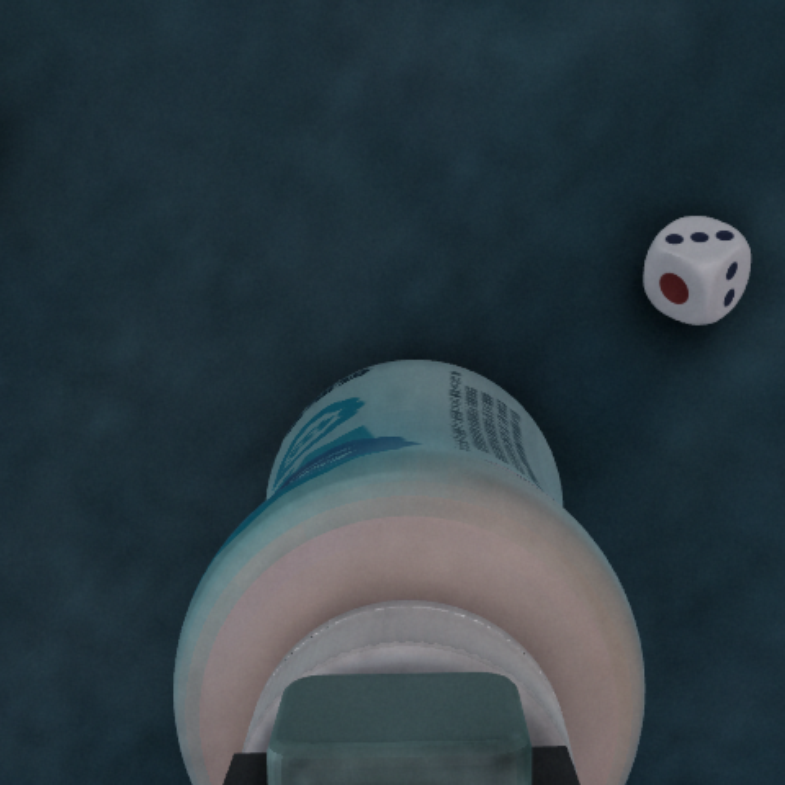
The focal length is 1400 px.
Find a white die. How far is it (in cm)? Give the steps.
Position in the image: (710, 267)
Endpoints: (679, 320), (713, 219)
Size in the image = √((713 - 679)² + (320 - 219)²) = 107 px
Actual size ≈ 2.3 cm
Depth = focal length · actual size / size in the image = 1400 · 2.3 / 107 = 30.1 cm
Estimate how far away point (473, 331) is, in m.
0.320
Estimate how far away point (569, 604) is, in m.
0.184
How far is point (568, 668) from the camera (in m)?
0.183
